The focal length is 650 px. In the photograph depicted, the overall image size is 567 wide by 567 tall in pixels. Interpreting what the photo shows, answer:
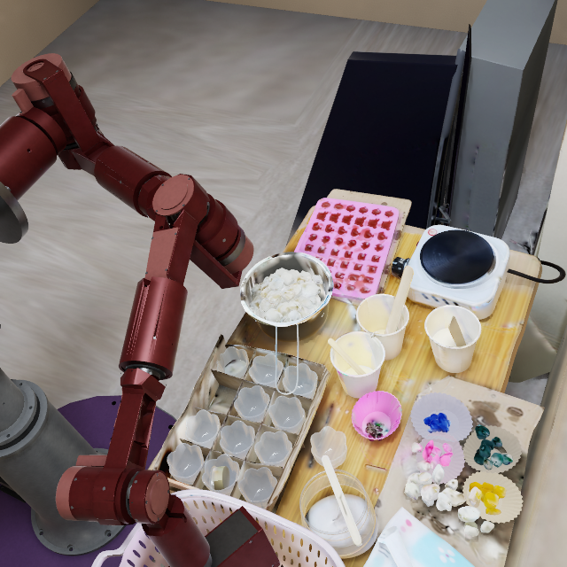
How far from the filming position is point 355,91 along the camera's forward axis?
1735 mm

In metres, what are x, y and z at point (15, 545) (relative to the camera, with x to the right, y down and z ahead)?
(-0.612, 0.598, 1.491)

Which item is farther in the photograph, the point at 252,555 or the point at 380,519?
the point at 380,519

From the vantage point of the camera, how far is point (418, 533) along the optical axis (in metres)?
0.836

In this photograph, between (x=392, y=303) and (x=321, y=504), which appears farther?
(x=392, y=303)

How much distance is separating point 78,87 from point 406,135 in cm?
95.7

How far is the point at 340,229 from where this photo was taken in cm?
125.9

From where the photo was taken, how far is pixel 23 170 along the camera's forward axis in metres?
0.965

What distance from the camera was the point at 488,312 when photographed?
1.078 meters

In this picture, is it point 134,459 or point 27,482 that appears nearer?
point 134,459

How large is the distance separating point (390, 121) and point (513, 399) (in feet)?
3.140

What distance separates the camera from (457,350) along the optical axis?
977 millimetres

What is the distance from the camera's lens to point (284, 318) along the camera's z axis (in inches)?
41.78

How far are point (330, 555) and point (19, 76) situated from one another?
2.696 ft

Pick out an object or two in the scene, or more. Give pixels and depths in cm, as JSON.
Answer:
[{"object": "beige board", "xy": [381, 199], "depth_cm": 130.2}, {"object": "translucent flower cup", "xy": [205, 431], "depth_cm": 102.5}]

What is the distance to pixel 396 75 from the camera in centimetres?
163.3

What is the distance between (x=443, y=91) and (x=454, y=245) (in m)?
0.623

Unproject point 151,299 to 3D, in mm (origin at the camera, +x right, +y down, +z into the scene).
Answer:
(-147, 18, 730)
